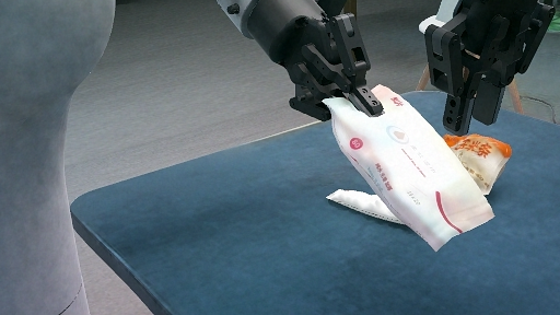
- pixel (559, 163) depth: 94.0 cm
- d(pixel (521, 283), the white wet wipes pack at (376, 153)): 21.1 cm
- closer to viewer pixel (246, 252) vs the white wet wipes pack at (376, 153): The white wet wipes pack at (376, 153)
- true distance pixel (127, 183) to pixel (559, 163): 60.5 cm
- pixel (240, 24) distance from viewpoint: 71.5 cm
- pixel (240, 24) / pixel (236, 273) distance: 26.6 cm
